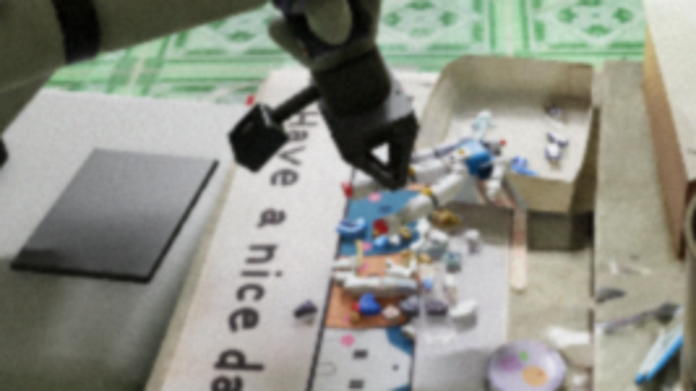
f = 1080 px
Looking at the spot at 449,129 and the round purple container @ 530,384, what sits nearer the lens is the round purple container @ 530,384.
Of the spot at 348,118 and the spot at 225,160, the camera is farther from the spot at 225,160.
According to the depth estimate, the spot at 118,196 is 122.5 cm from the camera.
